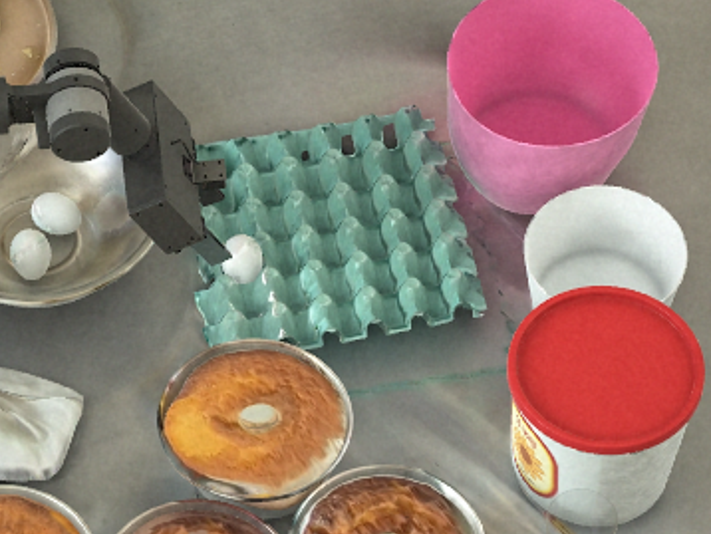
Not the pixel distance, the real one: how far is the dark ring cake seen at (378, 499) from the golden brown ring cake seen at (265, 465)?
Answer: 0.12 m
Where along the depth axis is the dark ring cake seen at (378, 499), counting from the camera?
Answer: 3.82 m
how about the margarine bucket seen at (590, 388), is it farther than 5 m from the camera
Answer: No
